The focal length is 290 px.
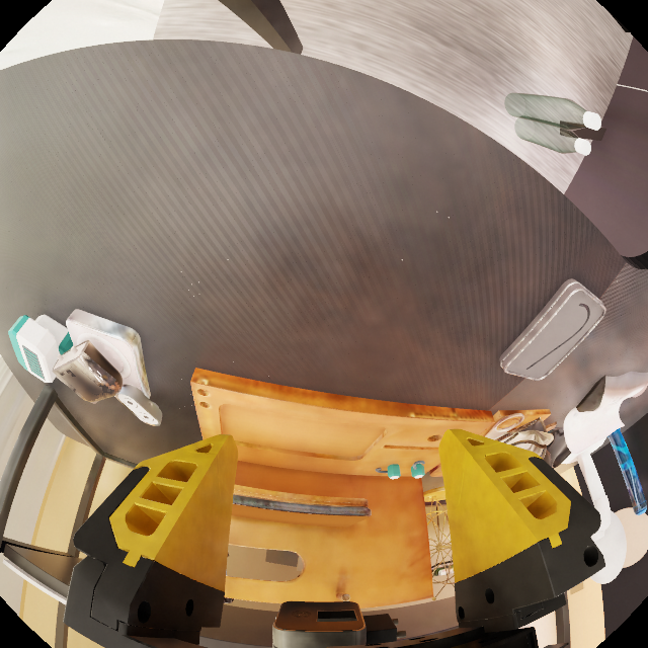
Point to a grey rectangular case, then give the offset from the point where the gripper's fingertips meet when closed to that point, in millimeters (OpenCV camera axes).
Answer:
(564, 313), offset (158, -55, 47)

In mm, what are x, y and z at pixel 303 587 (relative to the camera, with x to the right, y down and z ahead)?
(-21, 269, 211)

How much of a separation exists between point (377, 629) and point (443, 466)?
8.9 cm

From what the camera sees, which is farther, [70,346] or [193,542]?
[70,346]

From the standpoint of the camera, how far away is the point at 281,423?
0.243 meters

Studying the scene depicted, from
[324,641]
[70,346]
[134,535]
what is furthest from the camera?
[70,346]

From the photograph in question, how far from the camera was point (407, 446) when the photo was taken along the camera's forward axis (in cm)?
27.1

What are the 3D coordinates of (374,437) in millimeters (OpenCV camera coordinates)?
(48, 108, 260)

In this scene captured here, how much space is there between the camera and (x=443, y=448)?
0.340 feet

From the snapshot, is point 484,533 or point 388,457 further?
point 388,457

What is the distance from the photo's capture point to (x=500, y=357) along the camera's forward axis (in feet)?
0.633

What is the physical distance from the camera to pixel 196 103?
91 mm

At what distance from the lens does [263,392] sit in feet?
0.684

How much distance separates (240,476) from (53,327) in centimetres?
24.6

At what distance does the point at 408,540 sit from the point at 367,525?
57 millimetres

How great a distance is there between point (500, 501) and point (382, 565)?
0.932 ft

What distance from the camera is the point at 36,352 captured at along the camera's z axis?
14.1cm

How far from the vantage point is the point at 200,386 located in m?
0.200

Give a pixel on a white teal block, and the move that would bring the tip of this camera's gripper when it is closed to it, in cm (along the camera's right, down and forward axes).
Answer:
(34, 350), offset (-22.2, -2.8, 3.4)
